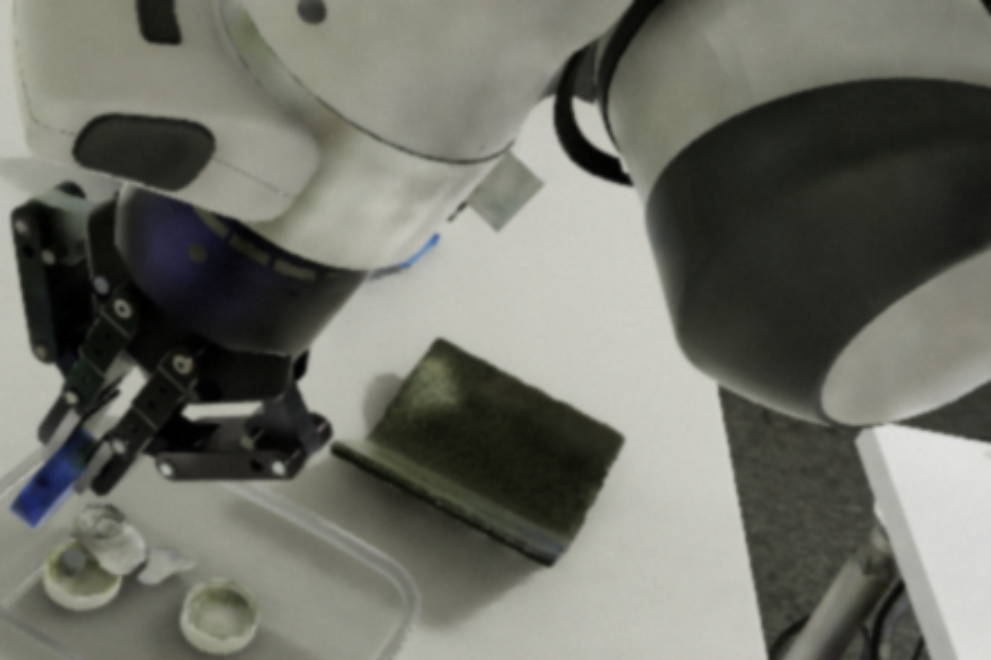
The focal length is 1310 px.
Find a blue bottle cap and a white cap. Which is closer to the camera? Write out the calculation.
Blue bottle cap: at (39, 498), depth ≈ 46.0 cm
White cap: at (230, 625), depth ≈ 55.7 cm
Comparison: 46.0 < 55.7
Answer: blue bottle cap
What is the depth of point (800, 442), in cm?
228.0
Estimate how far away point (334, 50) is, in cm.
30.6
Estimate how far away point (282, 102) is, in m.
0.316
